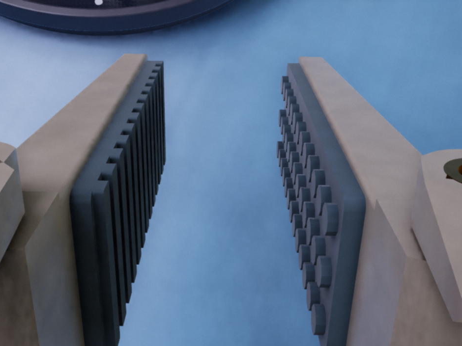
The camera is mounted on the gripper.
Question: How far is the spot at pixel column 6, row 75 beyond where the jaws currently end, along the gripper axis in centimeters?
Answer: 4.6 cm

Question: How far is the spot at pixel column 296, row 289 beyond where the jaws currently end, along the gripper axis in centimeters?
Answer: 1.1 cm

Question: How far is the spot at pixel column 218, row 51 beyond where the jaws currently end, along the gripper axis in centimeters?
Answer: 5.5 cm

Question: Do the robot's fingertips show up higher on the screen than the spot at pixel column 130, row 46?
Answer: no

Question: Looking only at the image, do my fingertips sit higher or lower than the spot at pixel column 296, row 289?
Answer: higher

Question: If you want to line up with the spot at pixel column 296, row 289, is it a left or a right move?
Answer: right

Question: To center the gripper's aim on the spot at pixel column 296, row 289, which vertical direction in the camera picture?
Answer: down

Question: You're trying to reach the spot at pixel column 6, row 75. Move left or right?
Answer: left

